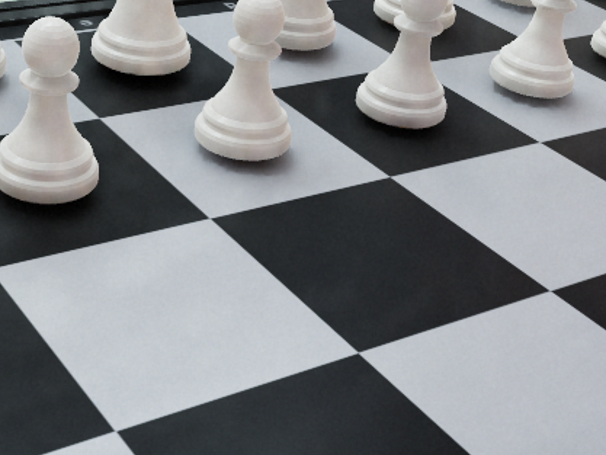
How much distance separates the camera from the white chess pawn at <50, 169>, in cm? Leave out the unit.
16.2
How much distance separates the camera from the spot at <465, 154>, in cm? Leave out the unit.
20.2
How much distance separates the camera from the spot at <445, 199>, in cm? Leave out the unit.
18.6
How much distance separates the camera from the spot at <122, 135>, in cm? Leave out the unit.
18.8
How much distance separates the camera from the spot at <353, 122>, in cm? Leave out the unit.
20.6
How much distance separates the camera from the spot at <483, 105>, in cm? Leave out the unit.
22.1
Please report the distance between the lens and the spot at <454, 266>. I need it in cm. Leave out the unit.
16.9
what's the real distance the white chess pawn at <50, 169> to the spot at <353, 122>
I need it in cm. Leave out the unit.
6.4
